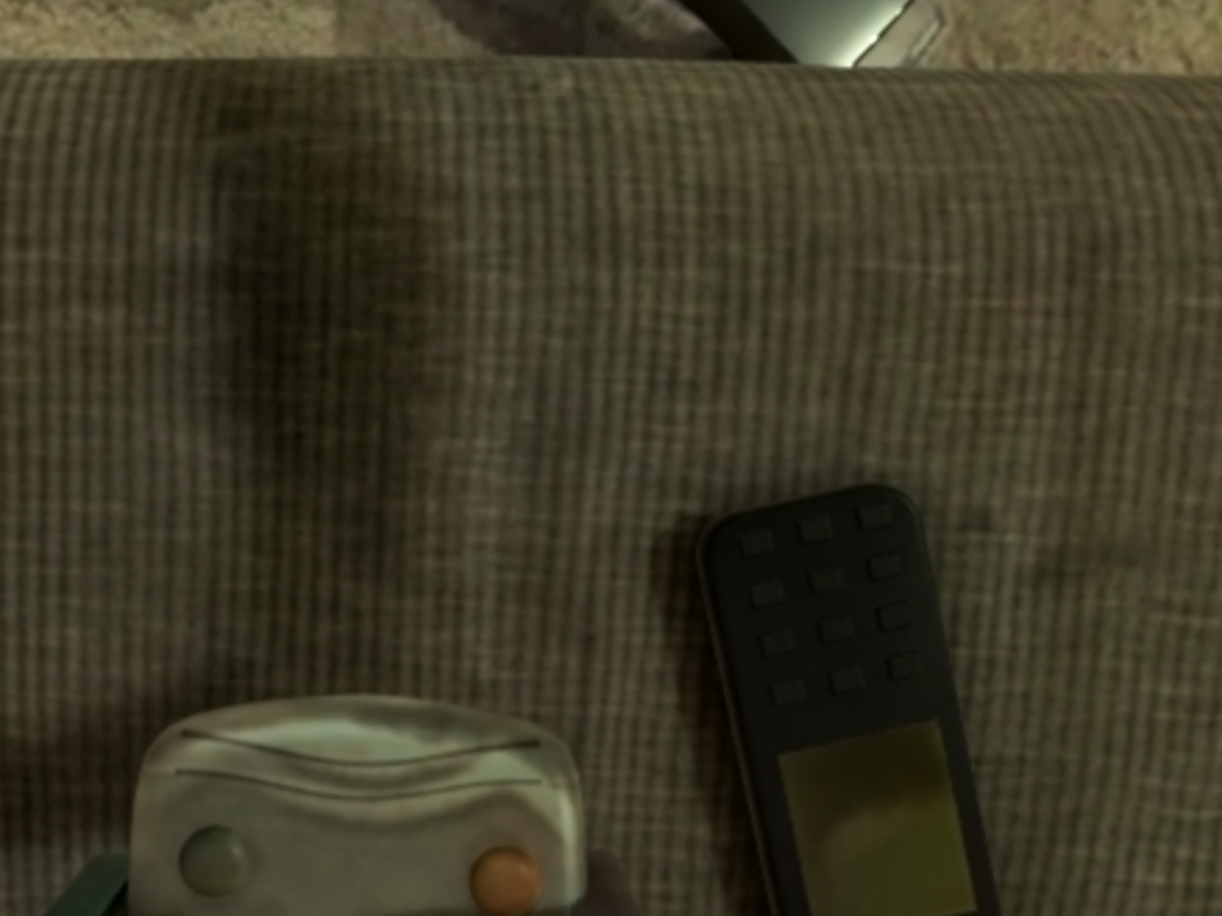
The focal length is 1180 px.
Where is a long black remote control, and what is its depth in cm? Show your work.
Location: (855, 864)
Edges: (749, 804), (971, 757)
Span in the image = √((971 - 749)² + (804 - 757)²) = 227 px
Real span ≈ 5.3 cm
Depth = focal length × real span / span in the image = 1180 × 5.3 / 227 = 27.6 cm
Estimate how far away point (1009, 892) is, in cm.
29.6
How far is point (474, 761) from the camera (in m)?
0.116
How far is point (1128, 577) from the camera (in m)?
0.291
